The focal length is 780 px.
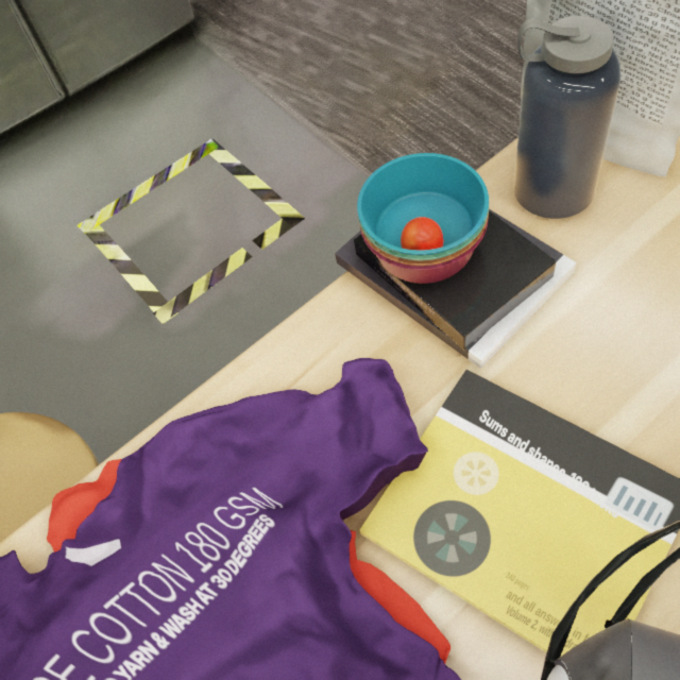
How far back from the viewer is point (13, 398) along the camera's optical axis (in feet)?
6.67

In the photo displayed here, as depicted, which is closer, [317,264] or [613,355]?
[613,355]

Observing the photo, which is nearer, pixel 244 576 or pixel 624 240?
pixel 244 576

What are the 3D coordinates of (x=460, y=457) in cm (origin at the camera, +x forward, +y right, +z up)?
(71.0, 10.9, -10.7)

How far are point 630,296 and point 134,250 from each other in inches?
68.10

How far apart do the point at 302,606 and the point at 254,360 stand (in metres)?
0.26

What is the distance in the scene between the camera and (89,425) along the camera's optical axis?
1.96 metres

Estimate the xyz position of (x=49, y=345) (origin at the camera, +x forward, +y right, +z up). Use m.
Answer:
(2.109, -0.784, -0.016)

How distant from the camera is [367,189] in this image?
0.76m

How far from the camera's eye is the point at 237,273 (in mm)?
2167

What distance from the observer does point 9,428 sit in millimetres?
1180

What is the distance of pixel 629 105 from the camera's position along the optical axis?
0.81 m

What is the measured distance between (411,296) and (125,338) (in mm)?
1463

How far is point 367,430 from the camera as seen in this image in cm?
69.2

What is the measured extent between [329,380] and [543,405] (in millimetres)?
207

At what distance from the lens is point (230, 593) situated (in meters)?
0.65

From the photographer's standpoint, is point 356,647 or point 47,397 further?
point 47,397
